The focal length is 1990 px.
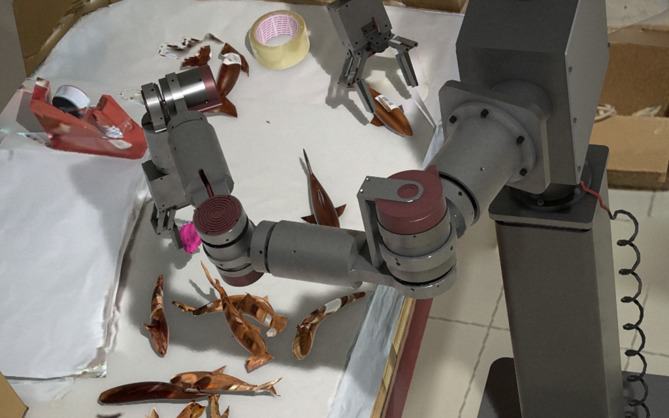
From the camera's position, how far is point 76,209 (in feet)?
11.295

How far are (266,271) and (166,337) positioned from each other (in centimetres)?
44.0

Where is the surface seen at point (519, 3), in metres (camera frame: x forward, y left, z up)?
(2.869, -0.266, 0.296)

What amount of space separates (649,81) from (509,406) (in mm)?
844

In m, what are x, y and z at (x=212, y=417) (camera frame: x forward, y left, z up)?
(3.077, 0.189, -0.321)

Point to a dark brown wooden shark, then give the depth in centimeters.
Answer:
[320,217], 331.8 centimeters

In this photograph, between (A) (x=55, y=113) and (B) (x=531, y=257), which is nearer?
(B) (x=531, y=257)

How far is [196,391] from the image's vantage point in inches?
122.44

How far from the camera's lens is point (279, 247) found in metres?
2.790

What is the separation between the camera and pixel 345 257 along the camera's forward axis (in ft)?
9.030

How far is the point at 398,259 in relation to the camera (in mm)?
2674

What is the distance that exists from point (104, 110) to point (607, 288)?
92.8 cm

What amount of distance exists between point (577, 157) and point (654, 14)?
1731mm

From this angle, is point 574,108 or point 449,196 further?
point 574,108

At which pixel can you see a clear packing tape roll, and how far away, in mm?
(263, 31), 3653 mm

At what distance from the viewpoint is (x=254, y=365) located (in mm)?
3150

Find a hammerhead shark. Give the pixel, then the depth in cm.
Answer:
(256, 345), 315.6 cm

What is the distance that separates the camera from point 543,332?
338.1 centimetres

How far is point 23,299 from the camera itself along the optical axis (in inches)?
130.87

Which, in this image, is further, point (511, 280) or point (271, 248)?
point (511, 280)

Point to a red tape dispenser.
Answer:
(68,104)
